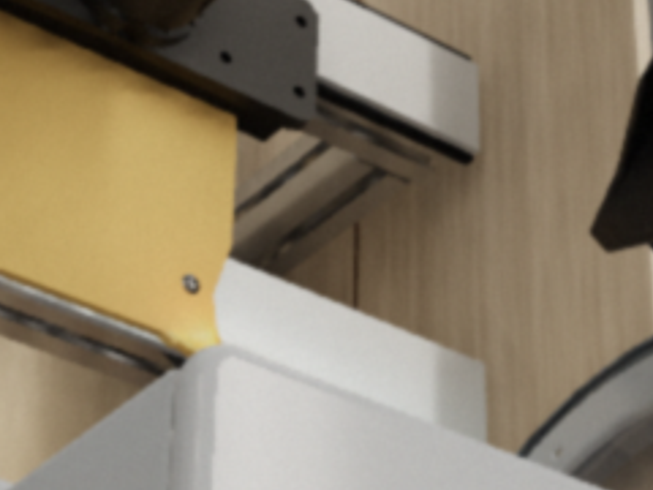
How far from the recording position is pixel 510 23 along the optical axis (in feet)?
3.74

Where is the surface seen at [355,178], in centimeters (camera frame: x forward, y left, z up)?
(114.1, -1.4, 3.4)

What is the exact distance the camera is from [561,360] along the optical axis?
1.00 meters

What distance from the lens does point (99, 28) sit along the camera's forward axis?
951mm

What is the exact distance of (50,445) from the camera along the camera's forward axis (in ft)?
3.78

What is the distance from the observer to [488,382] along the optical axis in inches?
41.13

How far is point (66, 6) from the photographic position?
0.94 meters

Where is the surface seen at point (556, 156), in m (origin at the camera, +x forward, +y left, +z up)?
(1.064, -0.108, 0.041)

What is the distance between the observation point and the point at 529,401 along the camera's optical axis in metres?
1.01

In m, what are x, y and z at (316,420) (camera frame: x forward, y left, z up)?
(0.414, 0.002, -0.032)

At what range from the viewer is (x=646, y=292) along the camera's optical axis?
973 mm

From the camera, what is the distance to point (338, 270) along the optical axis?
119.2 centimetres
